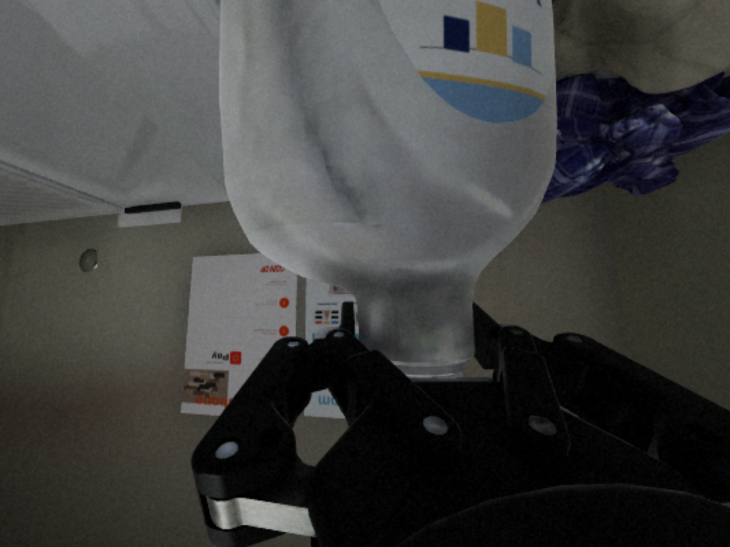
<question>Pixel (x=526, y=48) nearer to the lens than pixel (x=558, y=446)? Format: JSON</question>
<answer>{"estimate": false}</answer>
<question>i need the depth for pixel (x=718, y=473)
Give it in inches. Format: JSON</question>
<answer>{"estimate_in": 2.8}</answer>
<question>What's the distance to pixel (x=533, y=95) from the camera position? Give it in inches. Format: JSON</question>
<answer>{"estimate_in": 5.0}</answer>
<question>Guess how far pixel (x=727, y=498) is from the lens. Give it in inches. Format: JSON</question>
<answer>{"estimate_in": 2.7}</answer>
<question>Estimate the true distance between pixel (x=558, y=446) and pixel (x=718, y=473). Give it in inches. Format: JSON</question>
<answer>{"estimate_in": 1.5}</answer>
